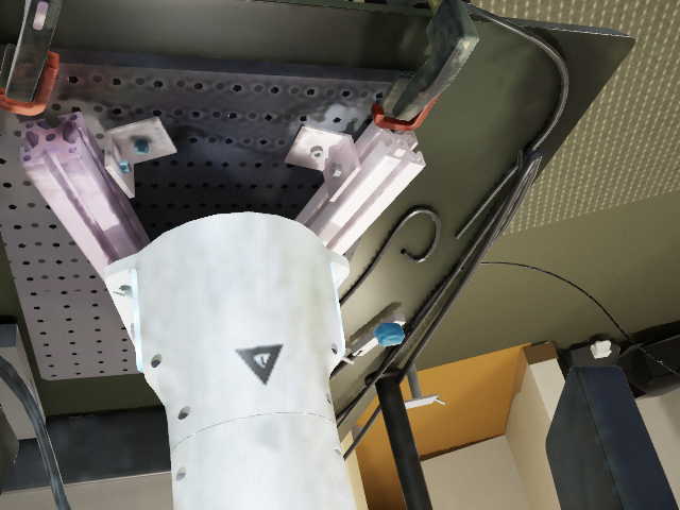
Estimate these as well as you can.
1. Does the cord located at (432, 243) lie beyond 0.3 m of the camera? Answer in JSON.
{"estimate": true}
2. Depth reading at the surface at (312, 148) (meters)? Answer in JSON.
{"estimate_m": 0.496}
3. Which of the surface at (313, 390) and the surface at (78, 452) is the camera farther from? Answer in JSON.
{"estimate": "surface at (78, 452)"}
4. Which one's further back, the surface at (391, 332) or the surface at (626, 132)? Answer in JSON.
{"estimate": "surface at (626, 132)"}
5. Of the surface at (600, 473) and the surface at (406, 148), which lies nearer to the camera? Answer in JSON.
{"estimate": "surface at (600, 473)"}
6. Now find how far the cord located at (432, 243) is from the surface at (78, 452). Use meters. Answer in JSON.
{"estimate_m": 0.535}
